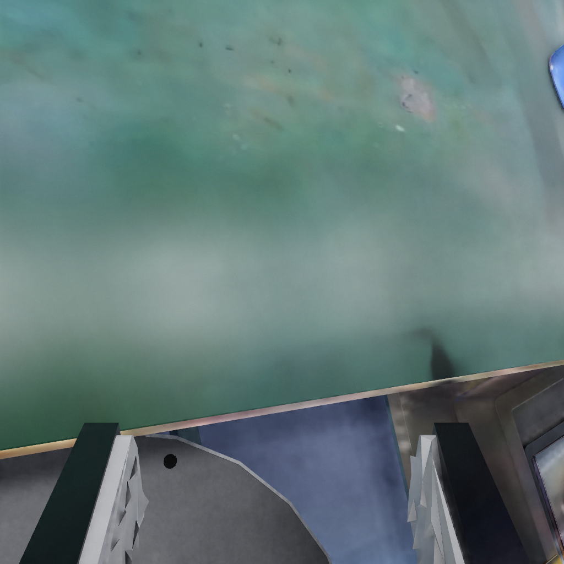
Query: Length of the straight line joining pixel (503, 475) and pixel (535, 466), in mm?
Result: 22 mm
Query: Is pixel (392, 31) less than 100 mm from the camera? Reply YES or NO.
Result: NO
Query: Can you measure pixel (392, 31) to pixel (169, 131), in mm?
Result: 97 mm
Query: What's the extra depth of pixel (552, 424) beyond pixel (169, 131), in mm?
Result: 304 mm
Query: From this vantage point, how far off is pixel (11, 369), in mm?
Result: 155 mm
Query: Farther one, pixel (535, 466) or pixel (386, 344)?
Result: pixel (535, 466)
